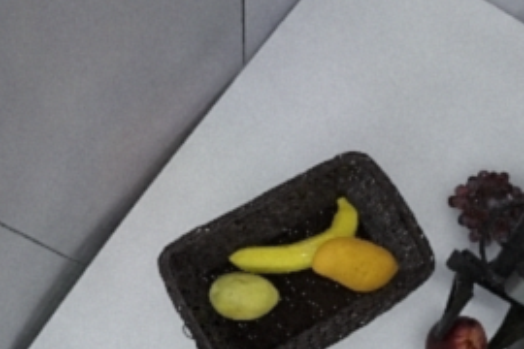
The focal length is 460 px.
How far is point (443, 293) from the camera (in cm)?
58.7
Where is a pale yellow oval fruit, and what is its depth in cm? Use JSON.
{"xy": [245, 289], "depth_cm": 51.6}
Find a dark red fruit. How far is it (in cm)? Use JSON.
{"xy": [462, 346], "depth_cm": 41.9}
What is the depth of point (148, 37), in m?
0.46
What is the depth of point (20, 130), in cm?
36.1
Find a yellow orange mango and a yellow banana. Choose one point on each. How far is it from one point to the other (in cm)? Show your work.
Yellow orange mango: pixel (354, 258), depth ≈ 53.1 cm
Yellow banana: pixel (270, 256), depth ≈ 56.0 cm
Difference across the image ≈ 10.0 cm
Depth difference = 56.0 - 53.1 = 2.9 cm
Distance = √(difference across the image² + depth difference²) = √(10.0² + 2.9²) = 10.4 cm
